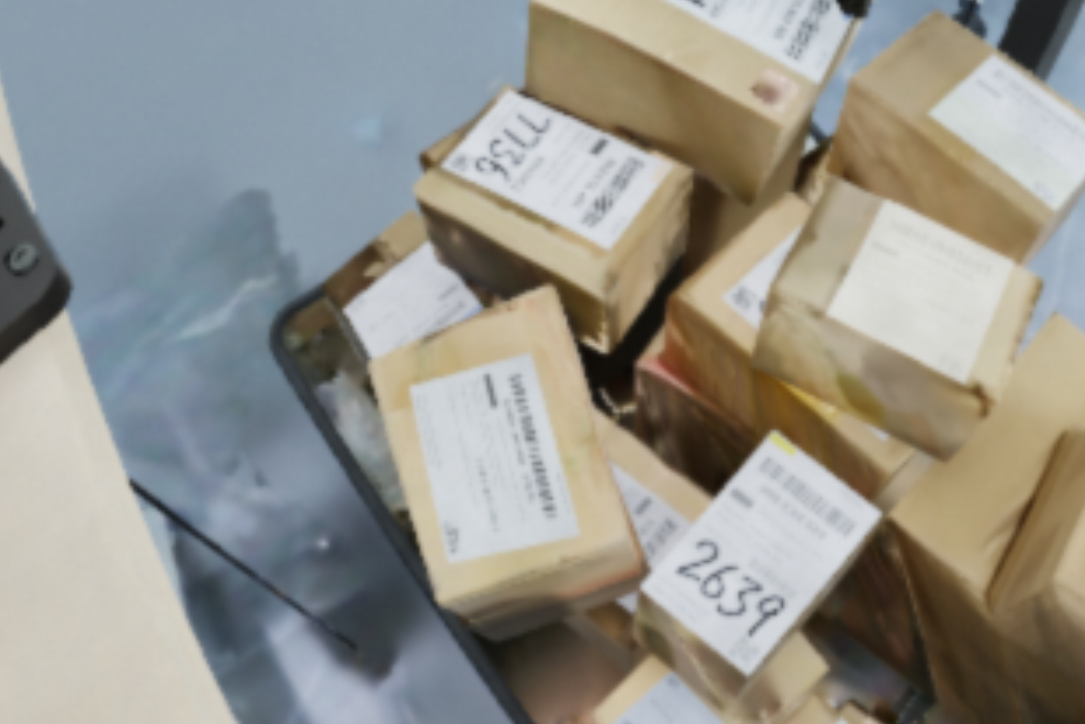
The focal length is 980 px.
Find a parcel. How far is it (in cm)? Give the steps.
Location: (540, 218)
Endpoints: (444, 151), (668, 272)
Apparent span = √((668 - 444)² + (272 - 151)²) = 255 px
True span ≈ 16.5 cm
Depth = focal length · true span / apparent span = 980 · 16.5 / 255 = 63.4 cm
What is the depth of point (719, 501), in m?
0.54
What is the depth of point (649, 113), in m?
0.57
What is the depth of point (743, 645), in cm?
50.0
